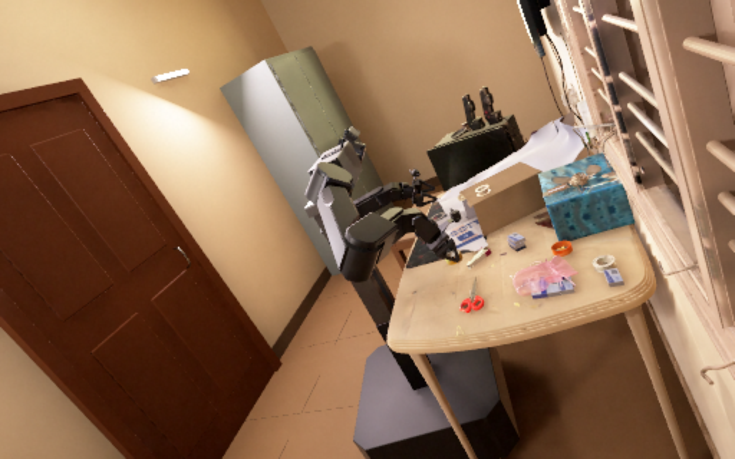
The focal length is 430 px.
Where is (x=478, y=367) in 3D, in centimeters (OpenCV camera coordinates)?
(44.7, 55.7, 173.4)

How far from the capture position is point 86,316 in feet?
6.637

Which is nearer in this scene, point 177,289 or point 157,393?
point 157,393

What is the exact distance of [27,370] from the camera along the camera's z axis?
1796 mm

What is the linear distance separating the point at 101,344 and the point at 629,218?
2.230m

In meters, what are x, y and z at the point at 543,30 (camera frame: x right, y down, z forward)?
(0.610, -0.689, 1.495)

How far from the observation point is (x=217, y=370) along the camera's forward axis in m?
2.544

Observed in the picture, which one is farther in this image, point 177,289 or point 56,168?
point 177,289

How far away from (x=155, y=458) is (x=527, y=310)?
1939 mm

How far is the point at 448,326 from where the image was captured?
1226mm

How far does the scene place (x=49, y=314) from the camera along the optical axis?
1893 mm

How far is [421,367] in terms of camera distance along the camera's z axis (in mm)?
1376

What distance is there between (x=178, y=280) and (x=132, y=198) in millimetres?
523

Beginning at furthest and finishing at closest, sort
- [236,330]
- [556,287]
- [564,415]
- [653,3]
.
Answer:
[236,330] → [564,415] → [556,287] → [653,3]

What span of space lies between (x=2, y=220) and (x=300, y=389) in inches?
68.00

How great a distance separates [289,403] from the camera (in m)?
2.559

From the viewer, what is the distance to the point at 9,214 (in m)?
1.866
